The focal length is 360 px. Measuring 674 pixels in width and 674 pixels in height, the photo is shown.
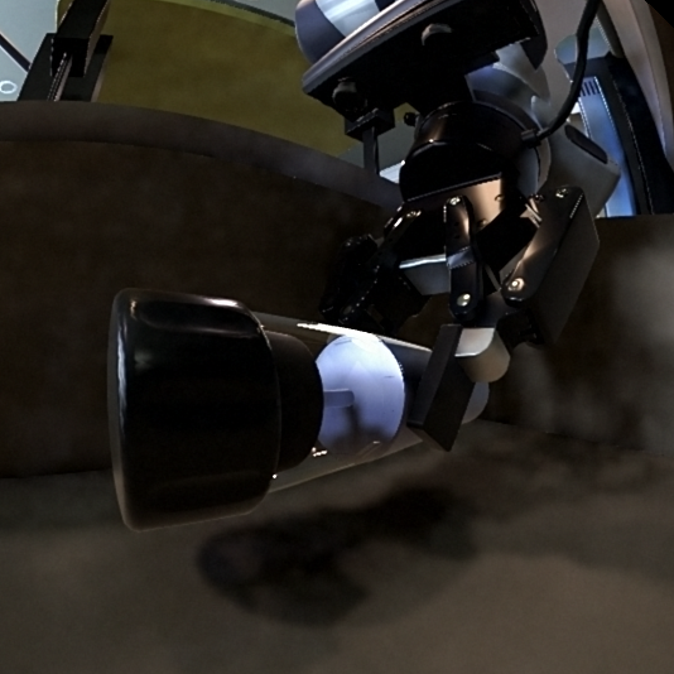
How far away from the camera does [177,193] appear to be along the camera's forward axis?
169 millimetres

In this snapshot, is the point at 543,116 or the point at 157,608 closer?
the point at 157,608

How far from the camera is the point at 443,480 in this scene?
0.518ft

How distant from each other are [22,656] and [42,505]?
8.4cm

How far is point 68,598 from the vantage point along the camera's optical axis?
0.173ft

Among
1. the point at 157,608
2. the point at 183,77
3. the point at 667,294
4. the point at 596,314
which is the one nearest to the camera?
the point at 157,608

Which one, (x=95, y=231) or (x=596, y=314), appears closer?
(x=95, y=231)

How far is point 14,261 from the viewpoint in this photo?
116 millimetres

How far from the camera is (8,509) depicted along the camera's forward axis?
84 mm

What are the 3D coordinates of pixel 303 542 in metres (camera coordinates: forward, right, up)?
(0.100, -0.010, -0.065)

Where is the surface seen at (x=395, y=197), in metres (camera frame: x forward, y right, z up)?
(0.295, 0.052, 0.122)

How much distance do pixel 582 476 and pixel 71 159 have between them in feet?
1.028

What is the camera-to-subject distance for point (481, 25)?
0.354 feet

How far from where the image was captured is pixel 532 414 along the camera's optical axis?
0.866 feet

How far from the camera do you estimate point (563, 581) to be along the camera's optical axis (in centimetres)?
7.2

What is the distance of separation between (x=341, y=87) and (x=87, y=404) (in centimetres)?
20.8

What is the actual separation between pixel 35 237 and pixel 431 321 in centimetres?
29.0

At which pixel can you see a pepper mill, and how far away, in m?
(306, 404), 0.076 m
